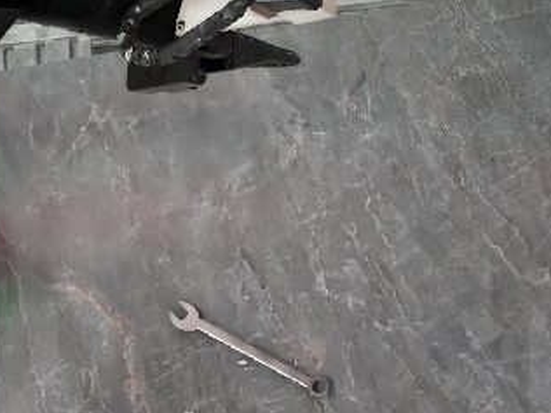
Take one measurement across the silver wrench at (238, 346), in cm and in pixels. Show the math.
Physical size ≈ 13.0 cm
Opposite edges: (185, 317), (327, 395)
Size in pixels = √((327 - 185)² + (395 - 317)²) = 162 px
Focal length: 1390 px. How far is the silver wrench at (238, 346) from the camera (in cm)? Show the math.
Distance = focal length · physical size / size in pixels = 1390 · 13.0 / 162 = 111.5 cm
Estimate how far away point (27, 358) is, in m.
1.127
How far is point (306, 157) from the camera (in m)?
1.181
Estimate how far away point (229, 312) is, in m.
1.133
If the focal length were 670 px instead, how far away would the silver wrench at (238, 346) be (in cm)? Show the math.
Distance = focal length · physical size / size in pixels = 670 · 13.0 / 162 = 53.8 cm
